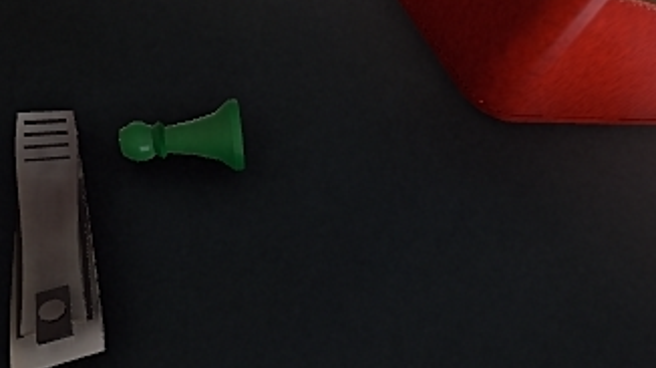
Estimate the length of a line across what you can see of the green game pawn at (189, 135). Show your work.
Actual size ~ 2.6 cm
Edge pixels: (118, 135), (241, 135)
Size in pixels = 241 - 118 = 123 px
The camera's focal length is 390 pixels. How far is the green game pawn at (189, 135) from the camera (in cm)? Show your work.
Depth = focal length * actual size / size in pixels = 390 * 2.6 / 123 = 8.2 cm
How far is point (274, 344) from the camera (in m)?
0.08
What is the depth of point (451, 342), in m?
0.09
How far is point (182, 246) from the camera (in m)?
0.08
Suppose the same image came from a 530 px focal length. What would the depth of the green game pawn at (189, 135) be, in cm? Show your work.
Depth = focal length * actual size / size in pixels = 530 * 2.6 / 123 = 11.2 cm
